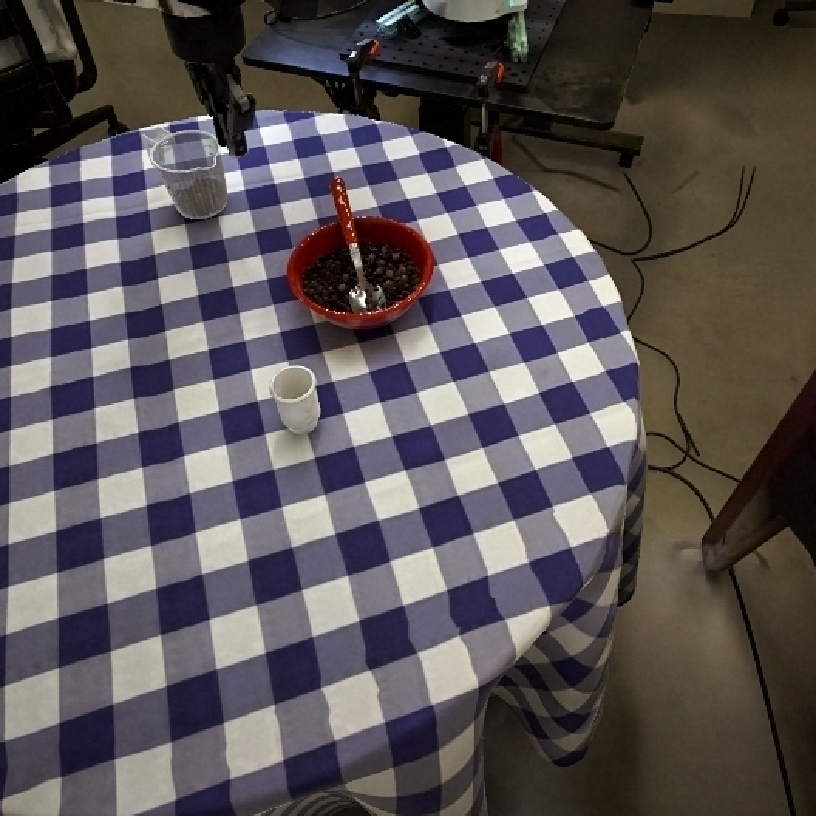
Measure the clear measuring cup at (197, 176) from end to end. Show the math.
Physical size ≈ 11.1 cm
Edges: (173, 132), (218, 213)
Apparent size = √((218 - 173)² + (213 - 132)²) = 93 px
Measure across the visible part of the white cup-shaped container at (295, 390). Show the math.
Physical size ≈ 4.0 cm
Edges: (276, 402), (318, 397)
Apparent size = √((318 - 276)² + (402 - 397)²) = 42 px
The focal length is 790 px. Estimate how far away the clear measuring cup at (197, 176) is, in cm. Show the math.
Distance = focal length × physical size / apparent size = 790 × 11.1 / 93 = 94.3 cm
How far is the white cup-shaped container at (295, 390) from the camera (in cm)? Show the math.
Distance = focal length × physical size / apparent size = 790 × 4.0 / 42 = 75.2 cm
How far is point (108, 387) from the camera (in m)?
0.841
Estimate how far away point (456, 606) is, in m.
0.696
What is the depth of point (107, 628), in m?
0.678
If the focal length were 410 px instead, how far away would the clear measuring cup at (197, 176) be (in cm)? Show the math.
Distance = focal length × physical size / apparent size = 410 × 11.1 / 93 = 48.9 cm
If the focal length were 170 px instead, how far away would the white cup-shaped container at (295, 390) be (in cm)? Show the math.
Distance = focal length × physical size / apparent size = 170 × 4.0 / 42 = 16.2 cm
